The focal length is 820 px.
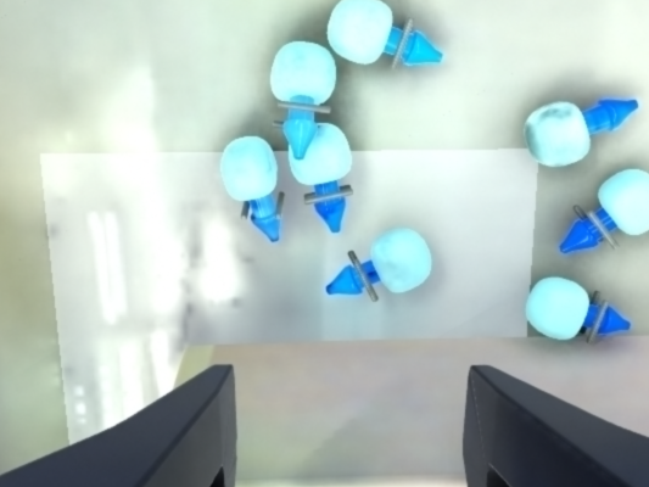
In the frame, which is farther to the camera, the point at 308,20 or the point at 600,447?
the point at 308,20

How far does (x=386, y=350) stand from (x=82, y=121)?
81 mm

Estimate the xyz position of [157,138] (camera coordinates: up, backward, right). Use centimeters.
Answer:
(2.2, -17.2, -3.5)

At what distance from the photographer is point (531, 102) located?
17.1 cm

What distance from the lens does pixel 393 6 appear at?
0.543 feet

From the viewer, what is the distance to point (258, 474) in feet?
0.434

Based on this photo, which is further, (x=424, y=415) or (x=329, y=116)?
(x=329, y=116)

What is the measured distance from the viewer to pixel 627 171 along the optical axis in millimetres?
171

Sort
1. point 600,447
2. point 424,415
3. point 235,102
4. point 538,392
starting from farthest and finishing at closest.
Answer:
point 235,102, point 424,415, point 538,392, point 600,447

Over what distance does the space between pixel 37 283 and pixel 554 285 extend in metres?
0.113

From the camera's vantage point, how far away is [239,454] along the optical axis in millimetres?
138

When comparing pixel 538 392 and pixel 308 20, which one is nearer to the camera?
pixel 538 392

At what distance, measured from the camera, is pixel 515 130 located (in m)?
0.173

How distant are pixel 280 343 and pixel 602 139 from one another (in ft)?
0.270

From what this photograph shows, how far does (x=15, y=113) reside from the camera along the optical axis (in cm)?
17.0

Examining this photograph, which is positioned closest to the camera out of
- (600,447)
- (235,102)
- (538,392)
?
(600,447)

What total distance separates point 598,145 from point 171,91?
0.091m

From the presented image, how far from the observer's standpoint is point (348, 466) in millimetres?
134

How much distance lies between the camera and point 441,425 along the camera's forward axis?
146 millimetres

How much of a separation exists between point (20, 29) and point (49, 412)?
8.6 cm

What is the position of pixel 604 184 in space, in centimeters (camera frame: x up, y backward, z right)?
(1.2, -17.2, 5.9)

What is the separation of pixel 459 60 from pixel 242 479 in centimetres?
9.4

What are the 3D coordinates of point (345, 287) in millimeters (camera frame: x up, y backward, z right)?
(-10, -175, 4)
